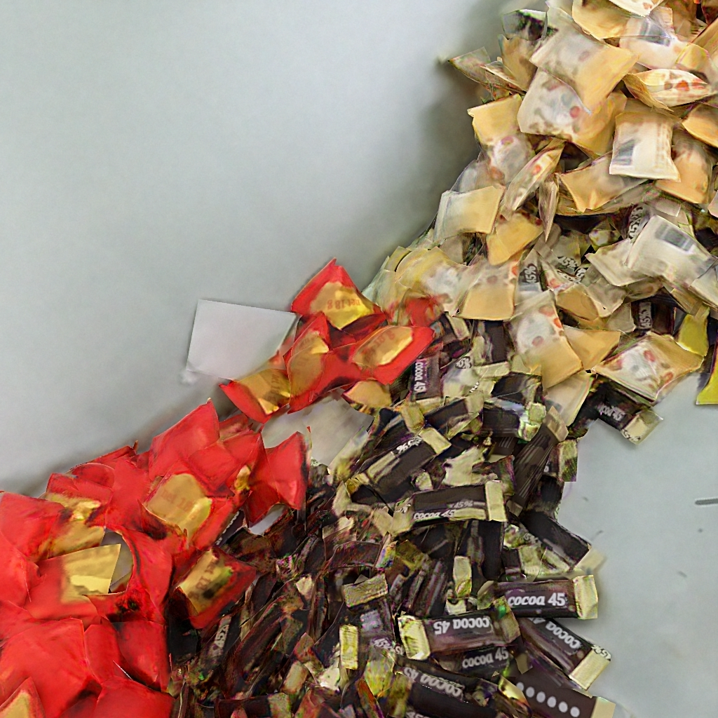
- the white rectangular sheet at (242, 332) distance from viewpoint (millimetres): 610
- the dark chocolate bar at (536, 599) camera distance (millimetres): 428
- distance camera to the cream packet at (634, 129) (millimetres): 502
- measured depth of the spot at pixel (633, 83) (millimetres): 496
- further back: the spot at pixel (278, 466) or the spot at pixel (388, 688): spot at pixel (278, 466)
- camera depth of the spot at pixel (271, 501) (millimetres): 550
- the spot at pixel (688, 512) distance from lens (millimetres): 436
